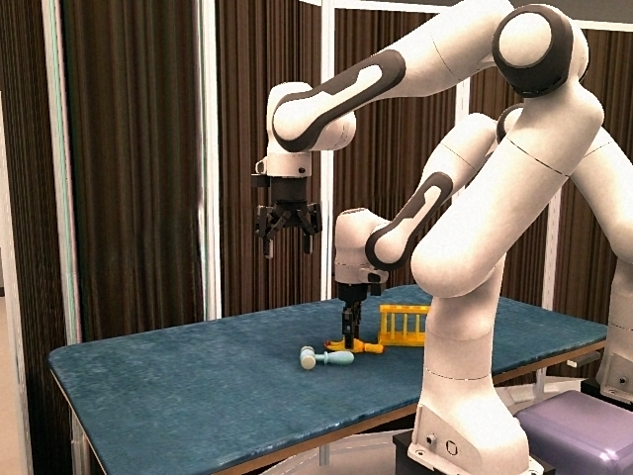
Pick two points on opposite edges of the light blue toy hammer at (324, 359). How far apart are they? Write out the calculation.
True span ≈ 12.0 cm
Opposite edges: (299, 356), (349, 363)
Apparent span = √((349 − 299)² + (363 − 356)²) = 50 px
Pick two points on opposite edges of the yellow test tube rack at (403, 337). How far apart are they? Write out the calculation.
True span ≈ 10.3 cm
Opposite edges: (403, 345), (404, 305)
Apparent span = √((404 − 403)² + (345 − 305)²) = 40 px
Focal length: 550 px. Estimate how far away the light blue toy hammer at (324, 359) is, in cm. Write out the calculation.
Depth = focal length × true span / apparent span = 550 × 12.0 / 50 = 132.0 cm
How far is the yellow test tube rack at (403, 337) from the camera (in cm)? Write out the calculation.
Depth = focal length × true span / apparent span = 550 × 10.3 / 40 = 141.6 cm
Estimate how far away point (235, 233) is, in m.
1.743
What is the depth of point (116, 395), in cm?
115.7
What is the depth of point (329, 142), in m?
0.992
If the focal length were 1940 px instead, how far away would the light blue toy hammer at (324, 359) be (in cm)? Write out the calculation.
Depth = focal length × true span / apparent span = 1940 × 12.0 / 50 = 465.6 cm
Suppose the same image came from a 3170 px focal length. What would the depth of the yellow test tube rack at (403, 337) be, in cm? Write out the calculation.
Depth = focal length × true span / apparent span = 3170 × 10.3 / 40 = 816.3 cm
